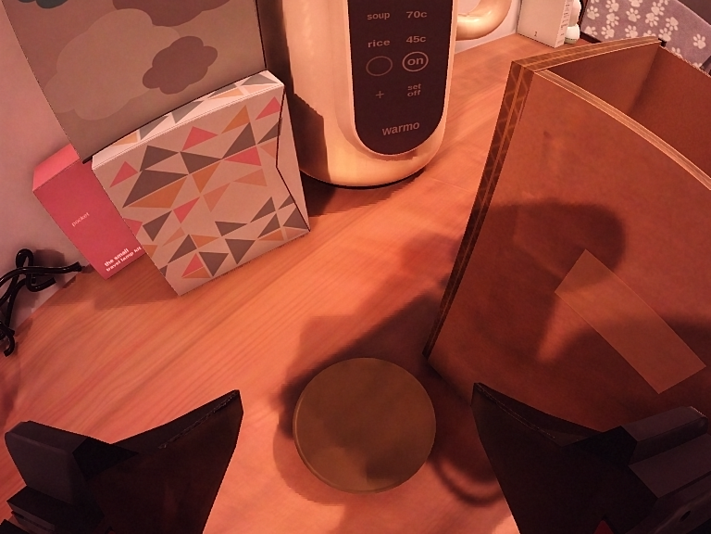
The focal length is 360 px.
### Of the black cord at (x=47, y=271) and the can at (x=384, y=443), which sits deeper in the scene?
the black cord

### Need depth of the patterned box at (x=192, y=224) from the camera.
20.6cm

### Ranking the surface at (x=428, y=42) and the surface at (x=375, y=432) by distance from the camera, which comes out farther?
the surface at (x=428, y=42)

### Estimate the distance from the camera to the surface at (x=6, y=465).
15.6cm

### Please tell me the depth of the surface at (x=31, y=266) as seen from the camera.
20.7cm

### How far are the can at (x=384, y=443) and the patterned box at (x=192, y=224) from each other?
16.4cm

### Need depth of the surface at (x=369, y=126) from the camera.
22.3cm

### Say the depth of the surface at (x=308, y=89).
21.8cm

